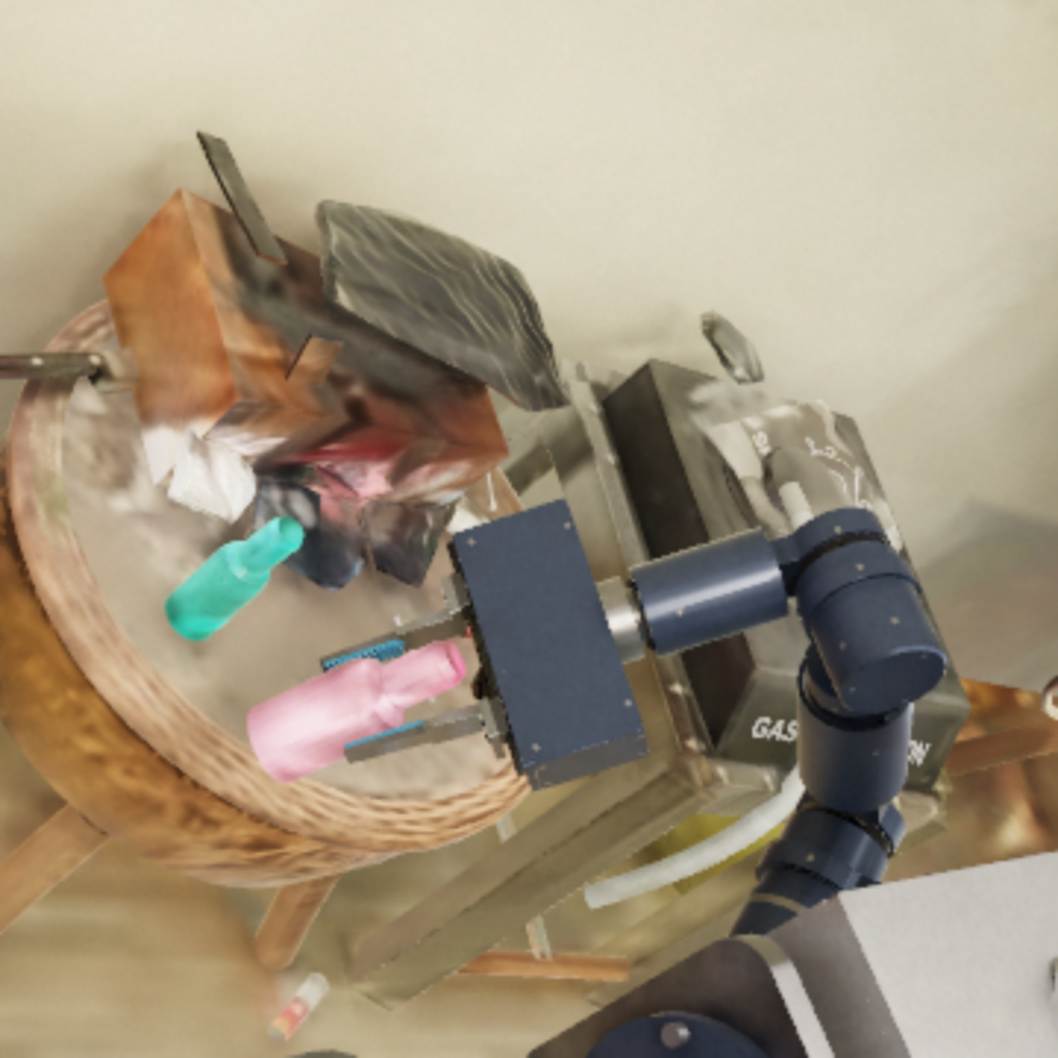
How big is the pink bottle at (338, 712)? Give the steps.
Real size ≈ 11.2 cm
Opposite edges: (255, 754), (419, 672)
Apparent size = sqrt((419 - 255)^2 + (754 - 672)^2) = 183 px
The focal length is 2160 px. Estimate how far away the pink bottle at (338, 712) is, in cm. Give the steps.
Distance from the camera = focal length * real size / apparent size = 2160 * 11.2 / 183 = 132.2 cm
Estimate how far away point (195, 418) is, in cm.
162.0
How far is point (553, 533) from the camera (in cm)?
130.6
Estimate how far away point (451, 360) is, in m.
1.612
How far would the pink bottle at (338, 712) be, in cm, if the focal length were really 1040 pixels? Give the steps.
Distance from the camera = focal length * real size / apparent size = 1040 * 11.2 / 183 = 63.7 cm
